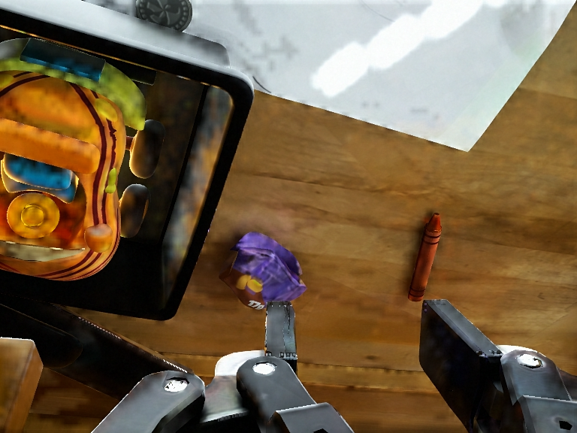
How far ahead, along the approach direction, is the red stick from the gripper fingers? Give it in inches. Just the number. 7.2
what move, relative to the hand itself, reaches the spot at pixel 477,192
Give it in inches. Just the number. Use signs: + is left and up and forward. [-4.2, 0.2, 6.8]
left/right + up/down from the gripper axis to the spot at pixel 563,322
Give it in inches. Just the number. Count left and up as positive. [-8.5, -4.5]
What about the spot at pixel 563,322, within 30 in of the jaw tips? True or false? true
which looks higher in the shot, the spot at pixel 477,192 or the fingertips the spot at pixel 477,192
